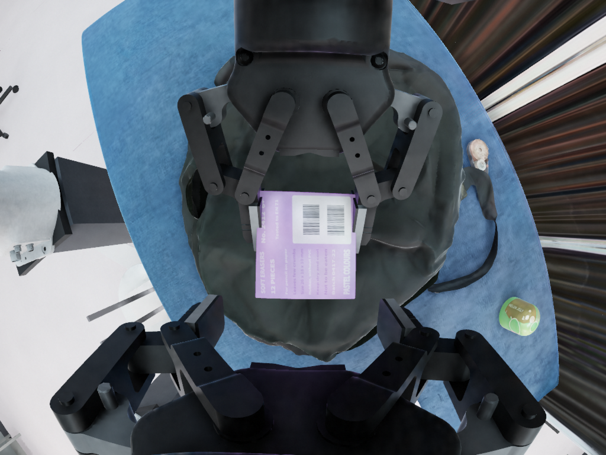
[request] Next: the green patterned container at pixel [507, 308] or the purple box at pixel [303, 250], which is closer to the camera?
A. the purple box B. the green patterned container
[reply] A
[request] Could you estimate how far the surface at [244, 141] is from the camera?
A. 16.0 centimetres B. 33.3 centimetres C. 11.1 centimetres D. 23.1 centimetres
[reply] B
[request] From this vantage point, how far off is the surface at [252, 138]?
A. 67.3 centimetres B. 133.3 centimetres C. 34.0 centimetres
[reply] C
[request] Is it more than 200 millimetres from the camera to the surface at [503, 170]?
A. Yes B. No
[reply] A
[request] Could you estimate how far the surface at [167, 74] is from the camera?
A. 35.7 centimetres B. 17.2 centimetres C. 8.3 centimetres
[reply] A
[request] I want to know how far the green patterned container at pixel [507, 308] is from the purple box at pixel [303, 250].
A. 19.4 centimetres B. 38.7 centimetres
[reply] B
